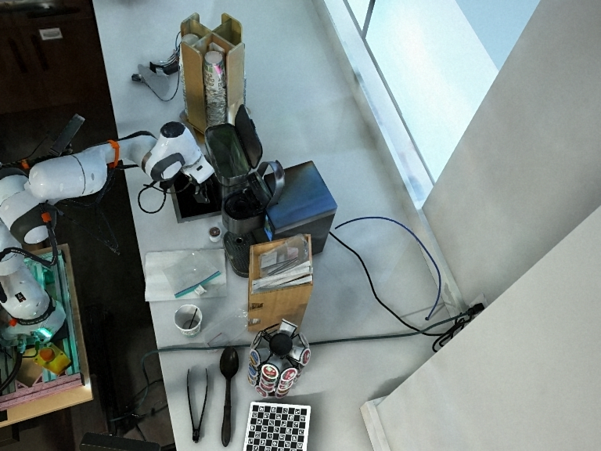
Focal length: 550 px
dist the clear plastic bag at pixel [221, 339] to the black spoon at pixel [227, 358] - 0.07 metres.
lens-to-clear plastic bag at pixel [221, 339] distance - 1.86 metres.
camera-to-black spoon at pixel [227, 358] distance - 1.83 metres.
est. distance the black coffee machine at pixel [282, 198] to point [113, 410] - 1.38 metres.
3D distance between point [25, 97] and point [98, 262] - 1.08 metres.
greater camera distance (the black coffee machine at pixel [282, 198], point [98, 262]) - Point [98, 262].
